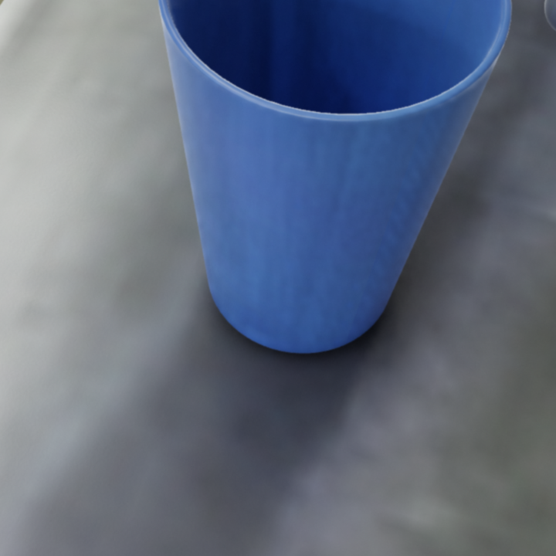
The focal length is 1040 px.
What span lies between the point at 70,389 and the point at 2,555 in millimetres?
52

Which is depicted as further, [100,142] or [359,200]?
[100,142]

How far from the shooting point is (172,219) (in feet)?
1.128

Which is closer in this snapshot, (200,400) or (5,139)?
(200,400)

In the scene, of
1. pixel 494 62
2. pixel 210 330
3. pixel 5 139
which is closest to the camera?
pixel 494 62

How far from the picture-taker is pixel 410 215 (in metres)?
0.261

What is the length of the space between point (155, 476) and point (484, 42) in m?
0.148

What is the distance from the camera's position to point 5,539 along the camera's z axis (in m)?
0.283

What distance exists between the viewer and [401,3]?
275mm

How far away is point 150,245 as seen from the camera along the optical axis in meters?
0.338

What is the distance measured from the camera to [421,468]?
301mm

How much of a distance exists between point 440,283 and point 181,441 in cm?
9.8

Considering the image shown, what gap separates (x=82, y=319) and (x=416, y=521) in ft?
0.385

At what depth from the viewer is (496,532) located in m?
0.291

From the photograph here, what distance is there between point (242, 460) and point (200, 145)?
9.9 cm

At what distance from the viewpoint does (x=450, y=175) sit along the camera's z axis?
0.360 meters

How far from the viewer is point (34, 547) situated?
282 millimetres

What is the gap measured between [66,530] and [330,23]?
0.157 meters

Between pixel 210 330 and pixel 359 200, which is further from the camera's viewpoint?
pixel 210 330

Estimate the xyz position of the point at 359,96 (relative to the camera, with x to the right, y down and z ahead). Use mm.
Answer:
(24, -53, 306)

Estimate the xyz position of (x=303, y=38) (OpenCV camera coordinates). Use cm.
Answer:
(0.7, -6.7, 29.3)

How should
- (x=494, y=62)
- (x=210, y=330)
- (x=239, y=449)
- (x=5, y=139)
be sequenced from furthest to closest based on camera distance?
(x=5, y=139) > (x=210, y=330) > (x=239, y=449) > (x=494, y=62)

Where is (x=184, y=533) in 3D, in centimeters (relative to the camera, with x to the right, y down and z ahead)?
(-2.6, 7.0, 28.7)
